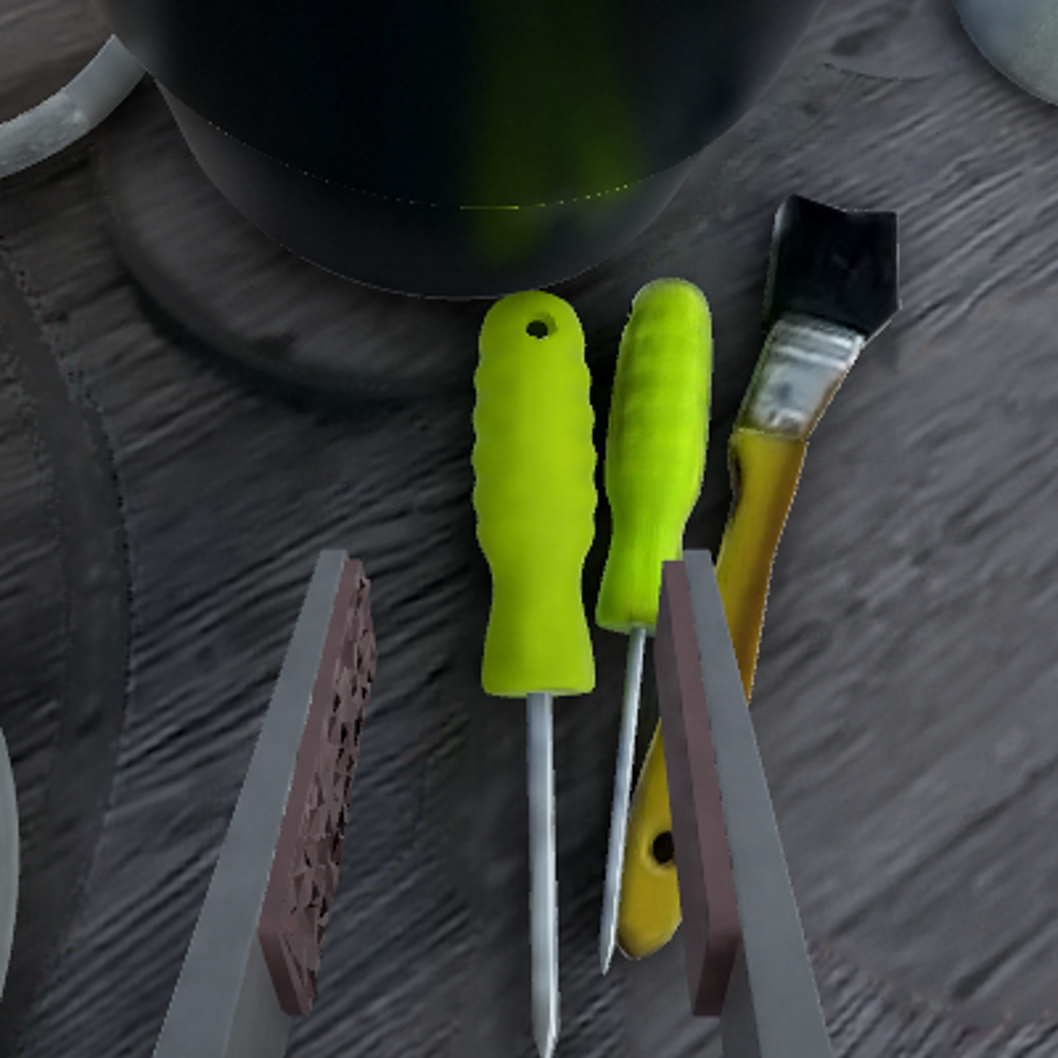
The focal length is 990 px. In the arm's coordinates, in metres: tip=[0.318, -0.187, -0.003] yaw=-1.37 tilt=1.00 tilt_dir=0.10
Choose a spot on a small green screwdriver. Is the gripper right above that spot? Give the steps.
Small green screwdriver: at (675, 437)
Where the gripper would land: (486, 658)
Error right in the picture ≈ 0.037 m
Error up in the picture ≈ 0.045 m
Picture right, in the arm's axes = (cos(yaw), sin(yaw)) = (cos(-1.37), sin(-1.37)) = (0.199, -0.980)
Picture up, in the arm's axes = (-sin(yaw), cos(yaw)) = (0.980, 0.199)
Move = error right × picture right + error up × picture up = 0.037 × (0.199, -0.980) + 0.045 × (0.980, 0.199) = (0.051, -0.027) m
New position = tip + move = (0.318, -0.187) + (0.051, -0.027) = (0.369, -0.214) m
Length of the move = √(0.051² + (-0.027)²) = 0.058 m
Lined up (within 0.02 m)? 0.058 ≥ 0.02, so no
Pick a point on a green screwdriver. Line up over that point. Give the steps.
Green screwdriver: at (535, 379)
Where the gripper would land: (486, 658)
Error right in the picture ≈ 0.008 m
Error up in the picture ≈ 0.054 m
Picture right, in the arm's axes = (cos(yaw), sin(yaw)) = (cos(-1.37), sin(-1.37)) = (0.199, -0.980)
Picture up, in the arm's axes = (-sin(yaw), cos(yaw)) = (0.980, 0.199)
Move = error right × picture right + error up × picture up = 0.008 × (0.199, -0.980) + 0.054 × (0.980, 0.199) = (0.055, 0.003) m
New position = tip + move = (0.318, -0.187) + (0.055, 0.003) = (0.373, -0.184) m
Length of the move = √(0.055² + 0.003²) = 0.055 m
Lined up before the move (within 0.02 m)? 0.055 ≥ 0.02, so no
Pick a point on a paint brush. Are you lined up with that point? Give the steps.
Paint brush: at (855, 271)
Where the gripper would land: (486, 658)
Error right in the picture ≈ 0.084 m
Error up in the picture ≈ 0.093 m
Picture right, in the arm's axes = (cos(yaw), sin(yaw)) = (cos(-1.37), sin(-1.37)) = (0.199, -0.980)
Picture up, in the arm's axes = (-sin(yaw), cos(yaw)) = (0.980, 0.199)
Move = error right × picture right + error up × picture up = 0.084 × (0.199, -0.980) + 0.093 × (0.980, 0.199) = (0.108, -0.064) m
New position = tip + move = (0.318, -0.187) + (0.108, -0.064) = (0.426, -0.251) m
Length of the move = √(0.108² + (-0.064)²) = 0.126 m
Lined up (within 0.02 m)? 0.126 ≥ 0.02, so no
